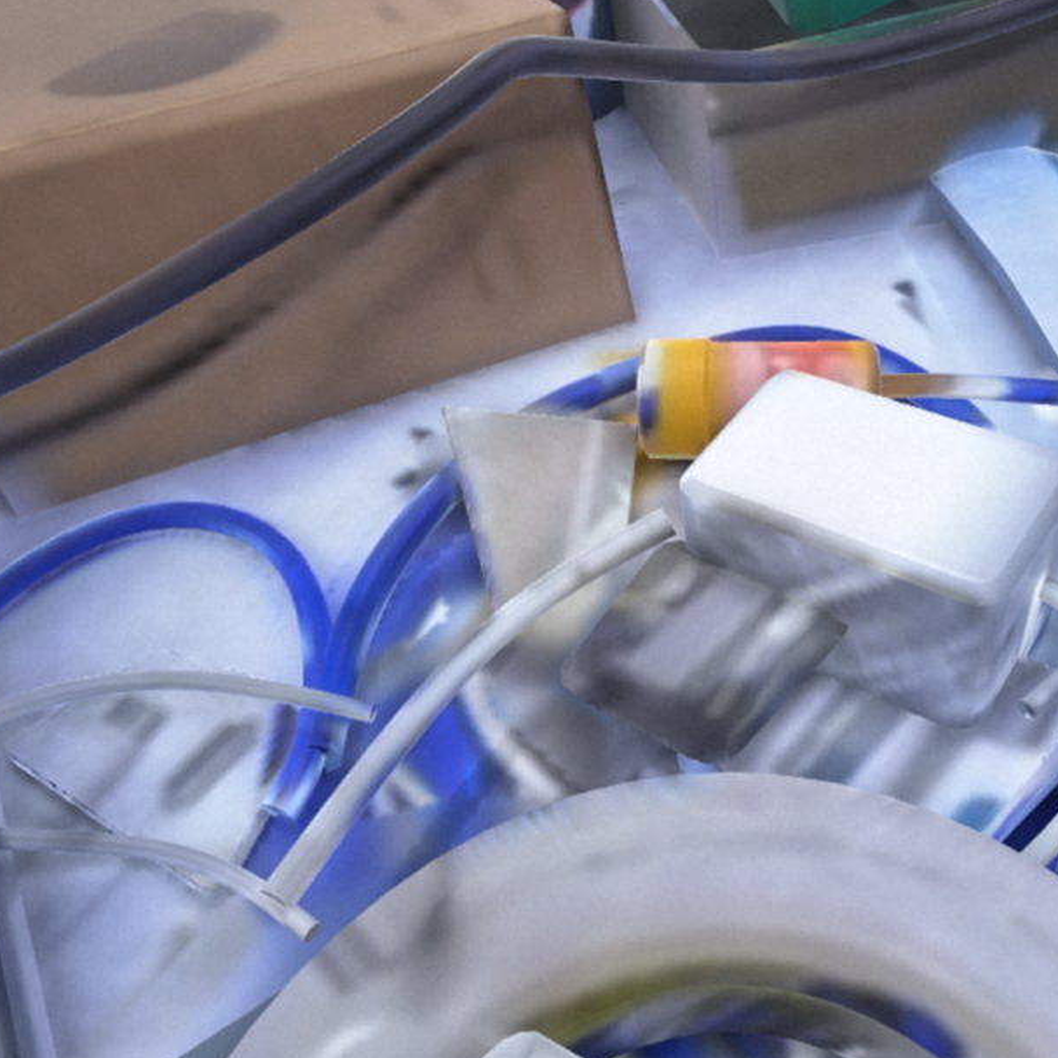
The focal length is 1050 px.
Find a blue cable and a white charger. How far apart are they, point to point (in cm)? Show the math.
Blue cable: pixel (344, 668), depth ≈ 17.6 cm
White charger: pixel (867, 583), depth ≈ 13.9 cm
Offset across the image ≈ 8.2 cm
Depth offset = 17.6 - 13.9 = 3.7 cm
Total distance = √(offset across the image² + depth offset²) = √(8.2² + 3.7²) = 9.0 cm
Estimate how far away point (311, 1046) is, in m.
0.108
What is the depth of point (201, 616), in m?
0.198
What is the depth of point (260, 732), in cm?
17.2
